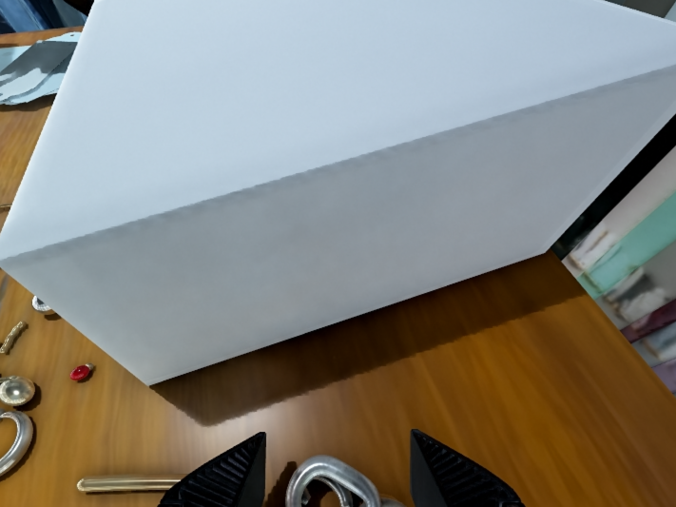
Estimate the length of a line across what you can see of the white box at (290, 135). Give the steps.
Actual size: about 27.2 cm
Endpoints: (0, 233), (651, 14)
Apparent size = sqrt((651 - 0)^2 + (233 - 14)^2) = 687 px
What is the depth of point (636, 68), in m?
0.132
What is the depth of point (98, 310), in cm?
12.9
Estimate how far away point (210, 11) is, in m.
0.199
